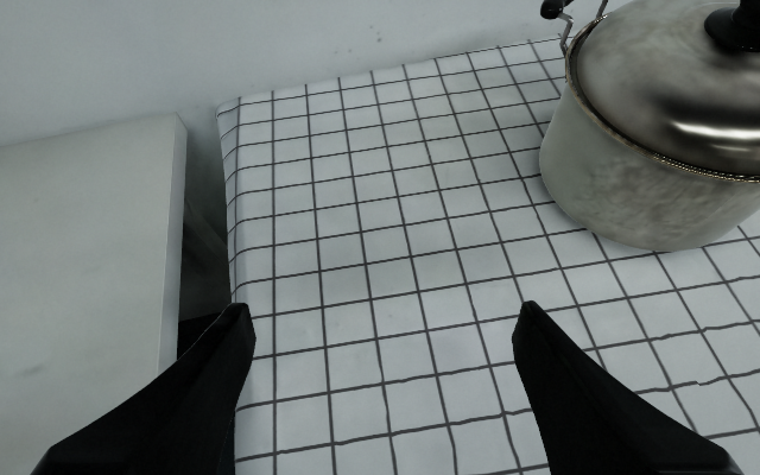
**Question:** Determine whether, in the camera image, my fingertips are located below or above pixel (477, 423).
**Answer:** The fingertips appear above pixel (477, 423) in the camera image.

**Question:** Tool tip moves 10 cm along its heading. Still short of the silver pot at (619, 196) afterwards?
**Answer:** yes

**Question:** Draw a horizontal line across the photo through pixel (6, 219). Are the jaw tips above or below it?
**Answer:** The jaw tips appear below pixel (6, 219) in the photo.

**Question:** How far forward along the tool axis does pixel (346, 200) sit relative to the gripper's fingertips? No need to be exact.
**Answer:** 28 cm or so.

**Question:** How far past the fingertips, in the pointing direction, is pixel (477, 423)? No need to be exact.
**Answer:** I'd say 7 cm.

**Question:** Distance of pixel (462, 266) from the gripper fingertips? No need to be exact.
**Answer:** That's about 25 cm.

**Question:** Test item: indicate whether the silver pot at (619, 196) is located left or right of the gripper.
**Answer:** Pretty sure it's right.

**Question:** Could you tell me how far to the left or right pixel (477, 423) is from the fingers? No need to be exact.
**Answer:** Roughly 8 cm right.

